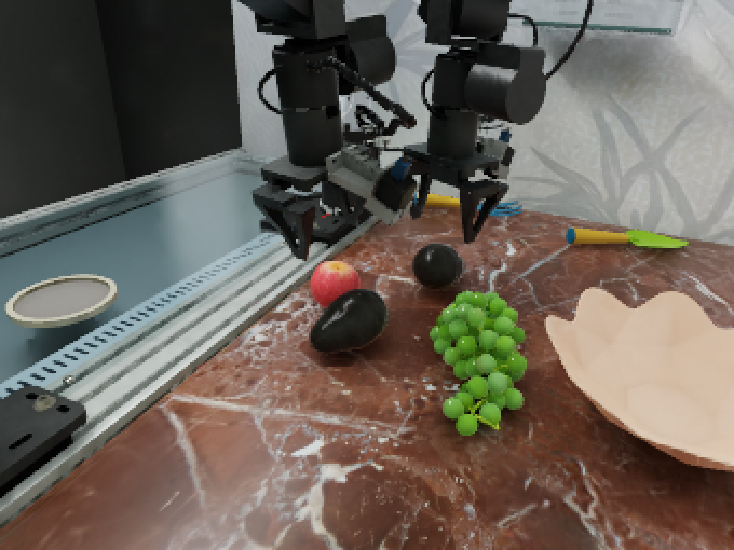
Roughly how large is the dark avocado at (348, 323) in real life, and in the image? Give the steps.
Physical size: about 9.0 cm
Edge pixels: (311, 348), (384, 300)
Apparent size = sqrt((384 - 311)^2 + (348 - 300)^2) = 87 px
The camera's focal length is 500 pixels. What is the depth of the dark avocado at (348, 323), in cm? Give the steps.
Depth = focal length * physical size / apparent size = 500 * 9.0 / 87 = 51.7 cm
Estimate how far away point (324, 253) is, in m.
0.728
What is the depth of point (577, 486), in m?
0.388
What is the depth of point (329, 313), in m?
0.505
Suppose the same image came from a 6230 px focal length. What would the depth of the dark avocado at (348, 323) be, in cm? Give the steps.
Depth = focal length * physical size / apparent size = 6230 * 9.0 / 87 = 644.5 cm
